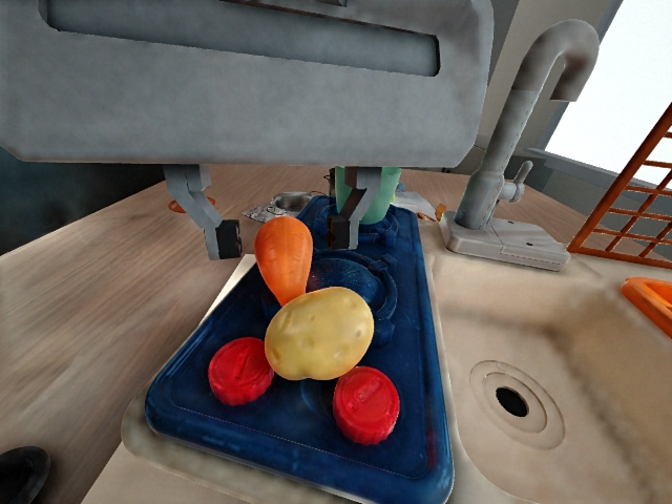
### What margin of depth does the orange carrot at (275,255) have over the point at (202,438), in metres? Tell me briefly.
About 0.039 metres further away.

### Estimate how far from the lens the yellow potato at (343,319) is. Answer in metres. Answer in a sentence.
I'd estimate 0.089 metres.

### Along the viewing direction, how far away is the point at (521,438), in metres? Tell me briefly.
0.148 metres.

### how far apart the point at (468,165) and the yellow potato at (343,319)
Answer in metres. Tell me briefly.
~1.930 metres

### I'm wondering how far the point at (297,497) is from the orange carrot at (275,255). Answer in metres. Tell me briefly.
~0.090 metres

